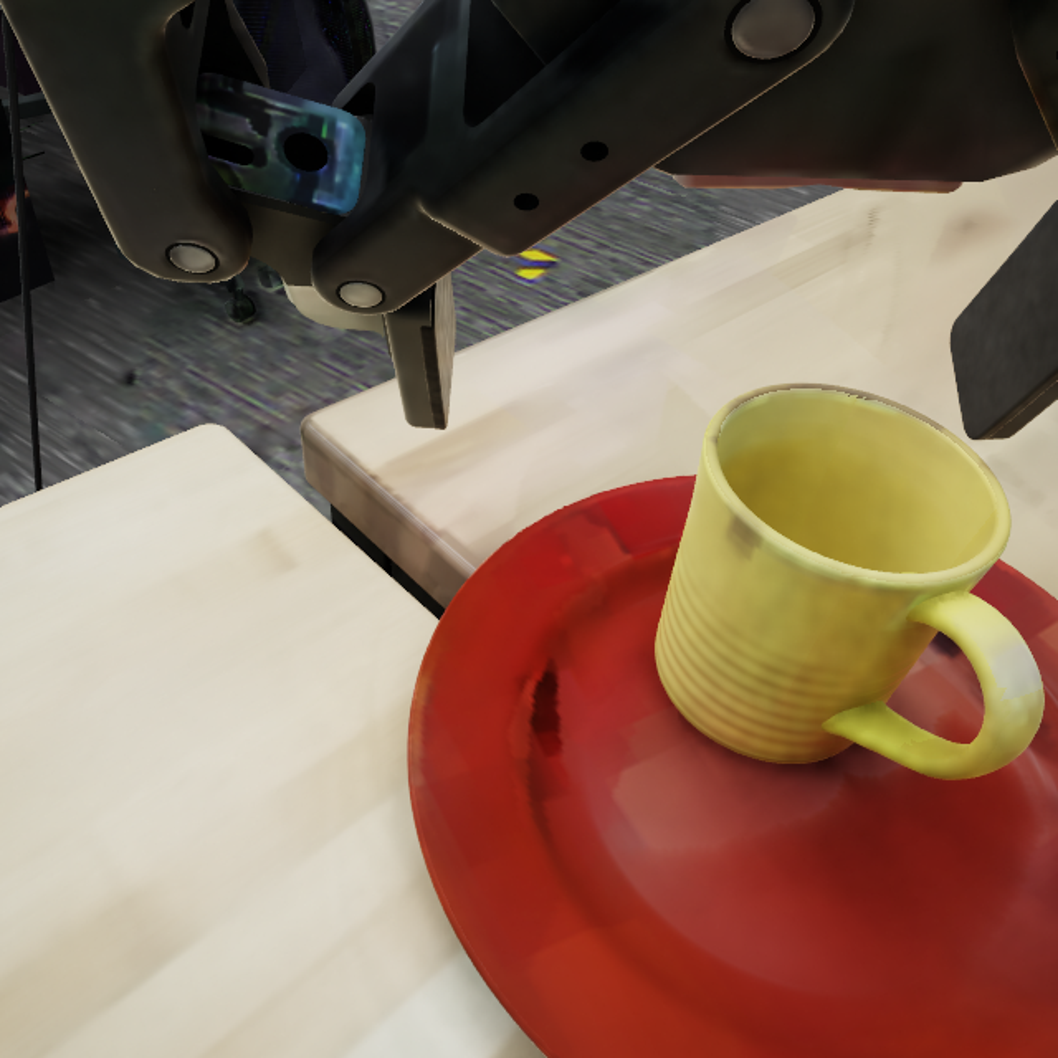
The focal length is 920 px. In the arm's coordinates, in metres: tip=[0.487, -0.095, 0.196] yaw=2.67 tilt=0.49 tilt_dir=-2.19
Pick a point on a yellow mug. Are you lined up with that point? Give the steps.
Yellow mug: at (824, 625)
Spot straight below the gripper: (572, 852)
Error right in the image ~ 0.062 m
Error up in the image ~ 0.034 m
Image right, in the arm's axes = (cos(yaw), sin(yaw)) = (cos(2.67), sin(2.67)) = (-0.891, 0.454)
Image up, in the arm's axes = (-sin(yaw), cos(yaw)) = (-0.454, -0.891)
Move = error right * image right + error up * image up = 0.062 * (-0.891, 0.454) + 0.034 * (-0.454, -0.891) = (-0.071, -0.002) m
Goal = tip + move = (0.487, -0.095) + (-0.071, -0.002) = (0.416, -0.097) m
Length of the move = sqrt((-0.071)**2 + (-0.002)**2) = 0.071 m
Lined up (within 0.02 m)? 0.071 >= 0.02, so no
